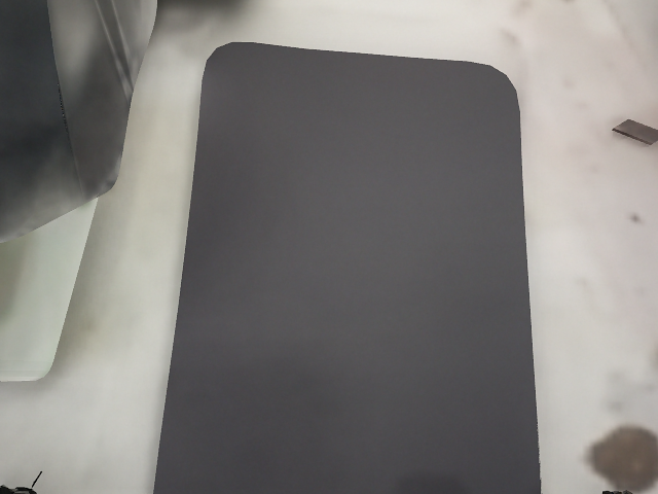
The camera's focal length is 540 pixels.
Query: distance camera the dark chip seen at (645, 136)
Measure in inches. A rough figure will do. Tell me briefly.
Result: The distance from the camera to the dark chip seen at (645, 136) is 5 in.
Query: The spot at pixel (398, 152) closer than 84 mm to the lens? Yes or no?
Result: No.
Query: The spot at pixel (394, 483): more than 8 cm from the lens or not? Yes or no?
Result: Yes.
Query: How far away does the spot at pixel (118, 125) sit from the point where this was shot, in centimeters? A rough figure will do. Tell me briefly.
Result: Measured from the camera, the spot at pixel (118, 125) is 9 cm away.
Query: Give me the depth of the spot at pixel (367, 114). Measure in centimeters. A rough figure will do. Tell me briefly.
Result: From the lens, the spot at pixel (367, 114) is about 13 cm away.
